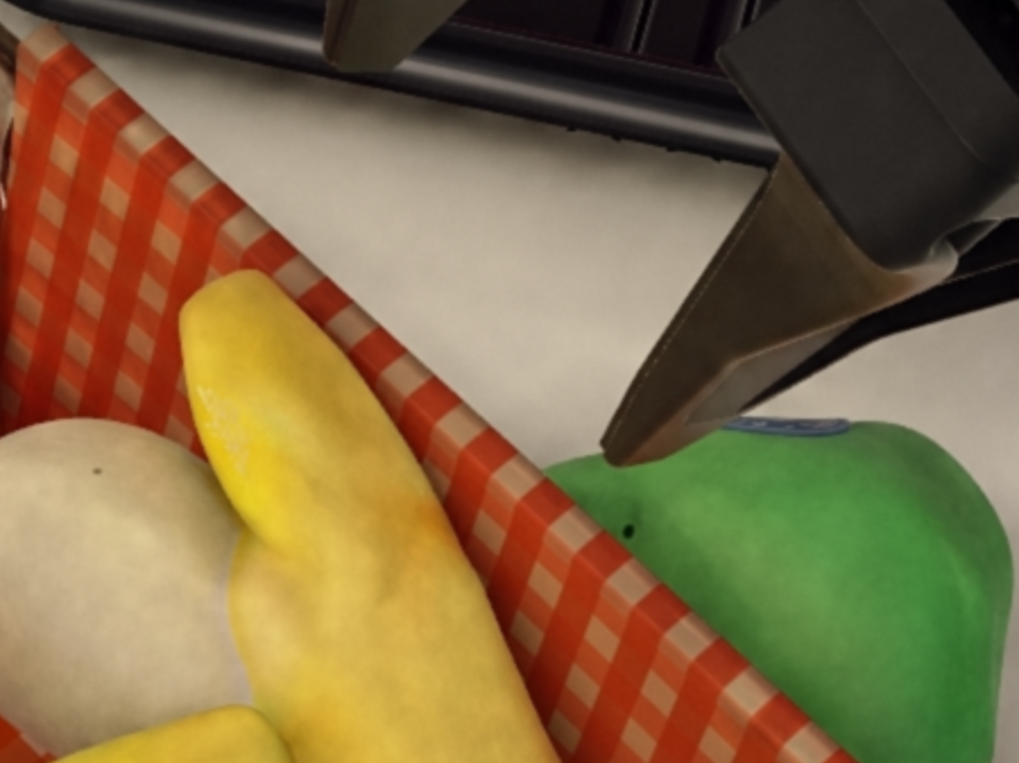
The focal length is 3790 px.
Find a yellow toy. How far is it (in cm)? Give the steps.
Location: (313, 551)
Edge pixels: (50, 751), (434, 495)
Apparent span = √((434 - 50)² + (751 - 495)²) = 462 px
Real span ≈ 5.9 cm
Distance from the camera = focal length × real span / apparent span = 3790 × 5.9 / 462 = 48.4 cm
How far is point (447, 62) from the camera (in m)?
0.618
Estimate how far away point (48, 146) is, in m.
0.534
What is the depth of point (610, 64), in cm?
61.7
